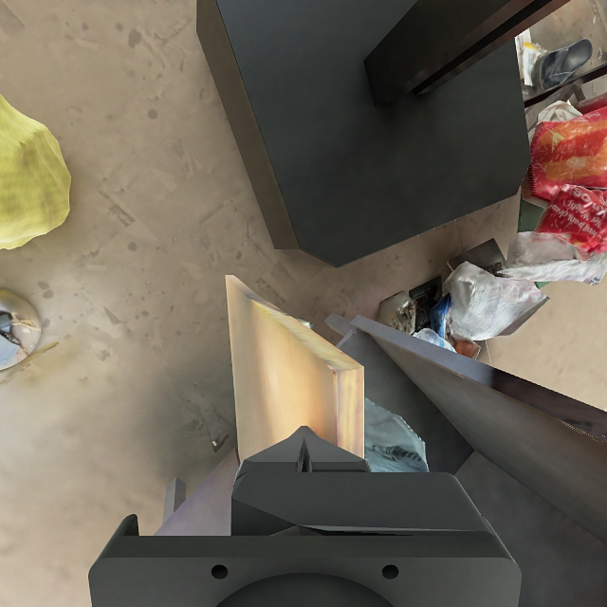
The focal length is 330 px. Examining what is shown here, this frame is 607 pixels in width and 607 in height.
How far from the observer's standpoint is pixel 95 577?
77 mm

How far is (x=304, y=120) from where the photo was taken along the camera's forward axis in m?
0.585

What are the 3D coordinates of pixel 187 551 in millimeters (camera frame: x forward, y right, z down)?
(77, -28, 59)

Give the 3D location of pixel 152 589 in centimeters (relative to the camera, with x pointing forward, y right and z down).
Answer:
(7.7, -3.6, 6.8)

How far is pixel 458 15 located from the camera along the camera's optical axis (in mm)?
413

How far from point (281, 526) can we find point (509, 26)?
0.641 metres

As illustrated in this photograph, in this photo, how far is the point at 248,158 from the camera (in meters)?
0.709

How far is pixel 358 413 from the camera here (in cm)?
14.6

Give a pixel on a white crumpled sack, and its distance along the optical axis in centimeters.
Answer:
(478, 306), 94.1 centimeters

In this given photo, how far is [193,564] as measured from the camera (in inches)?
3.00

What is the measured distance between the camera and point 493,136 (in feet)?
2.359

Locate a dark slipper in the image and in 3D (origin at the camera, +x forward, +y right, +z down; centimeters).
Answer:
[565, 58], at (105.7, 84.8, -79.3)

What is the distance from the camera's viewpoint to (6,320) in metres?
0.660

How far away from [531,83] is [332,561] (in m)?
1.442

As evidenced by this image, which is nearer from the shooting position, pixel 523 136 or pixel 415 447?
pixel 415 447

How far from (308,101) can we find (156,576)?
0.661 meters

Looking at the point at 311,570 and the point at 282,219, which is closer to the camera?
the point at 311,570

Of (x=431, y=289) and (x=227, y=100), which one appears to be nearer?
(x=227, y=100)

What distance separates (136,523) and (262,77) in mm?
640
